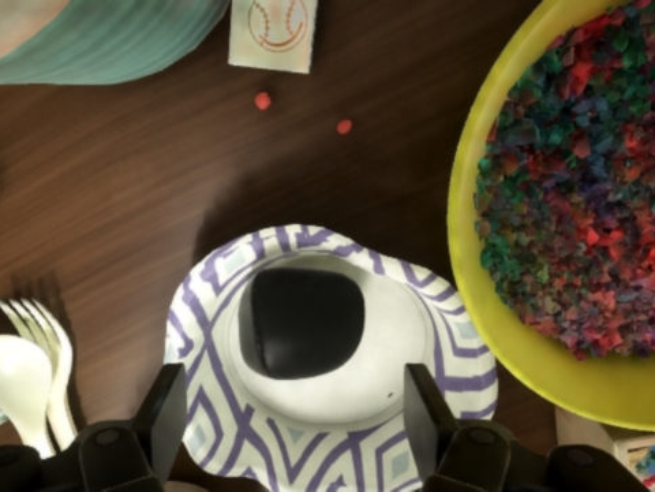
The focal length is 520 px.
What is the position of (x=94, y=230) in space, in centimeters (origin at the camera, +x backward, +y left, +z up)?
(-24.4, 11.1, 0.7)

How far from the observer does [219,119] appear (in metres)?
0.23

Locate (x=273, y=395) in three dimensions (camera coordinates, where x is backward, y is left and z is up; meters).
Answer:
(-0.271, 0.028, -0.078)

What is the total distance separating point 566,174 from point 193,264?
168 mm

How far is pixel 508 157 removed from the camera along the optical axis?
210mm

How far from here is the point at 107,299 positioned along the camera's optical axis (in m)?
0.26

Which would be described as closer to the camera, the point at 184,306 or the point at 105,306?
the point at 184,306

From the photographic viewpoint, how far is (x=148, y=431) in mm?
119

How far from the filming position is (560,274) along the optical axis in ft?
0.69

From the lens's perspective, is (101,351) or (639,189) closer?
(639,189)

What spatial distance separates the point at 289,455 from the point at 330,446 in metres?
0.02

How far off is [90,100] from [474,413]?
21.8 cm

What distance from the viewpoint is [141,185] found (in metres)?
0.24

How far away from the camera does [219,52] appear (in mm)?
220

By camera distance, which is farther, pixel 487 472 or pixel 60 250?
pixel 60 250

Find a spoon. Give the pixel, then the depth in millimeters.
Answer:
[25,395], 259 millimeters

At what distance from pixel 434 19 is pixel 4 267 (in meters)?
0.23

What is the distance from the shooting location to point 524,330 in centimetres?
21.0

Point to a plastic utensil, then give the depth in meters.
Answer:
(59,409), 0.261 meters
